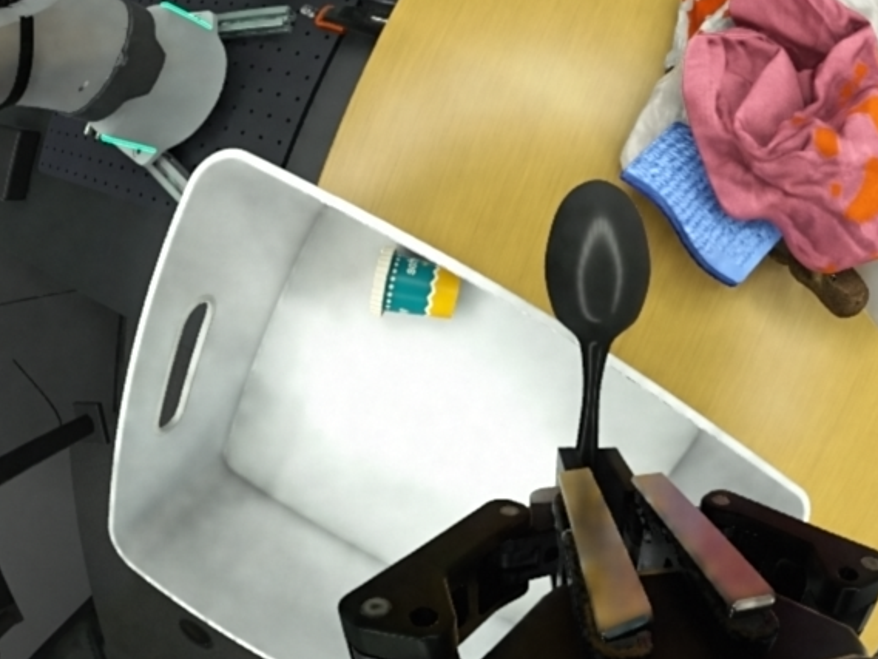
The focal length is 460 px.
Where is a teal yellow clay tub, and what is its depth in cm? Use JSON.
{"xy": [429, 289], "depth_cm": 30.2}
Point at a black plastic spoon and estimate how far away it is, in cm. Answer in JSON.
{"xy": [579, 269], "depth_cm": 13.9}
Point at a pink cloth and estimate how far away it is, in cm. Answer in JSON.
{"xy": [776, 107], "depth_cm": 21.6}
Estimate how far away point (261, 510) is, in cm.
37.0
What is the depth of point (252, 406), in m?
0.371
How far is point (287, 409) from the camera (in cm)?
37.0
